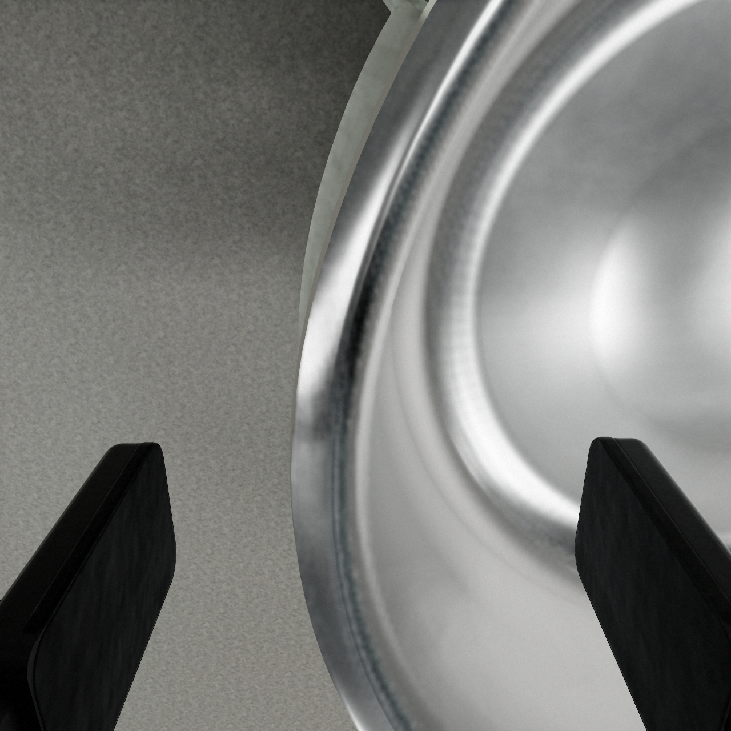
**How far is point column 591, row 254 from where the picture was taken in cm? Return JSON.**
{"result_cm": 17.9}

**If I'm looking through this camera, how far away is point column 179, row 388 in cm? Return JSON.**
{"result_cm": 23.9}

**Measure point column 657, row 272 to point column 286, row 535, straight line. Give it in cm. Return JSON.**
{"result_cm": 17.0}

